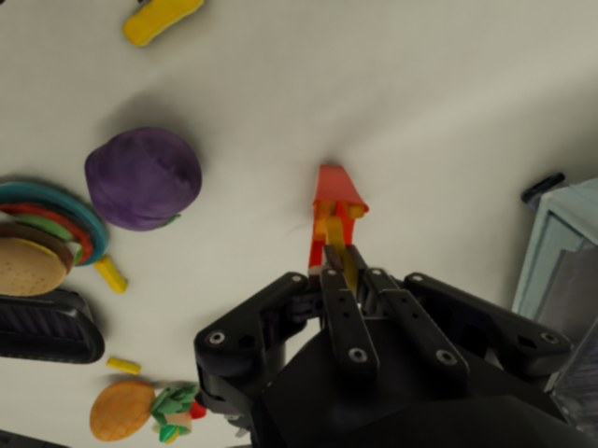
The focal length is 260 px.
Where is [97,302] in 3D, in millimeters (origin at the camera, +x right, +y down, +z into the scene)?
(-262, 103, 334)

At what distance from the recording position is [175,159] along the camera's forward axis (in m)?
0.16

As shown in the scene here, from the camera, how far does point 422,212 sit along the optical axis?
0.821ft

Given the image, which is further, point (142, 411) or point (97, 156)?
point (142, 411)

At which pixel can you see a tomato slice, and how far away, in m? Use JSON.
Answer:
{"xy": [28, 209], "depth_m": 0.214}

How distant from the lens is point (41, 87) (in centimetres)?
18.2

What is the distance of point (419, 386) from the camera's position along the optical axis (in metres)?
0.07

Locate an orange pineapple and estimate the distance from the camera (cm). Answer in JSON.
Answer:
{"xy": [112, 411], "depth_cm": 42.3}

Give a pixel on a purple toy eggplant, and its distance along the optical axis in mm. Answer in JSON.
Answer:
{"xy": [130, 199], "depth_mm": 163}

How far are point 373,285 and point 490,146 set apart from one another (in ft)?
0.58

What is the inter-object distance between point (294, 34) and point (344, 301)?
0.17 m

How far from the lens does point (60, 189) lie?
232mm

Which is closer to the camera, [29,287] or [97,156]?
[97,156]

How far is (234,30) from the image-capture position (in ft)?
0.54

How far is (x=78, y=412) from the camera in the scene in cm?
58.5

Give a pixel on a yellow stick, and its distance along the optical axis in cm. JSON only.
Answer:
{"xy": [124, 366], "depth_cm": 42.6}

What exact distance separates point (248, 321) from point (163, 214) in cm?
12.3

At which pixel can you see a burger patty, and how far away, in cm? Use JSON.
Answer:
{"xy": [53, 245], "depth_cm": 21.6}

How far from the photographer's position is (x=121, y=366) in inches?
16.65

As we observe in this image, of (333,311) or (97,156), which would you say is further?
(97,156)

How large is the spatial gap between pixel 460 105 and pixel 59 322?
53.2 cm

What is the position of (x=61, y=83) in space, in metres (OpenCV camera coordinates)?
(-0.167, -0.099, 0.181)
